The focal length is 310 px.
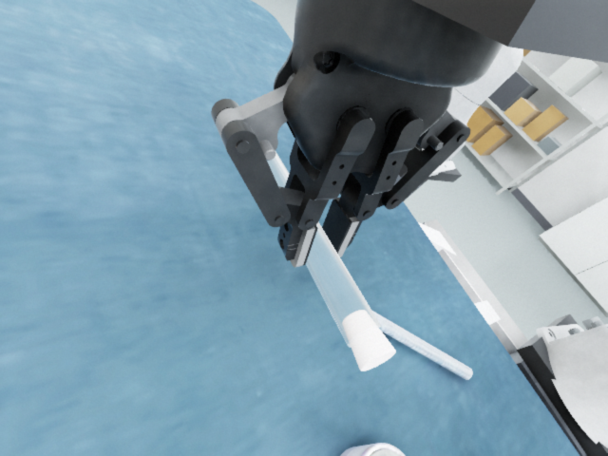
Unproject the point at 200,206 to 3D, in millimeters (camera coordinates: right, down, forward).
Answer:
(-103, -21, 315)

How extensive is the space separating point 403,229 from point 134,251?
0.371 meters

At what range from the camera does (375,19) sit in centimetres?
8.8

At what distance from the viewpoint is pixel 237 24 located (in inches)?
24.29

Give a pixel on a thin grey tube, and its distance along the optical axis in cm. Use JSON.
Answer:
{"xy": [437, 354], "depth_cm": 34.2}

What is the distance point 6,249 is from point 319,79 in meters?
0.240

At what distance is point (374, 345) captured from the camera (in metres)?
0.155

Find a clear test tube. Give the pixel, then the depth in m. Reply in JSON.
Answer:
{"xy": [353, 306], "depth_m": 0.168}

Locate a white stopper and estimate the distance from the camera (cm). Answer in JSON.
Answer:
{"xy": [370, 345], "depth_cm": 15.6}

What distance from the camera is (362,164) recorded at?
0.495ft

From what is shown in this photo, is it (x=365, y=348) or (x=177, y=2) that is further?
(x=177, y=2)

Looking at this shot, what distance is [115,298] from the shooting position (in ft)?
0.748

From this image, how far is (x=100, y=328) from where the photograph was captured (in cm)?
21.3

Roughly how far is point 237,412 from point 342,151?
20.1cm

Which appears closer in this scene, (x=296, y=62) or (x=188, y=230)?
(x=296, y=62)

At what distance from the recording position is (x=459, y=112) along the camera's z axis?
21.38 inches

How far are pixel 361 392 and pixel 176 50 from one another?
0.500 meters

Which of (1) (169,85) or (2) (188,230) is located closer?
(2) (188,230)

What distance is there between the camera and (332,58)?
0.107 metres

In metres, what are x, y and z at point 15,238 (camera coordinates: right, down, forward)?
(-0.201, 0.008, 0.218)
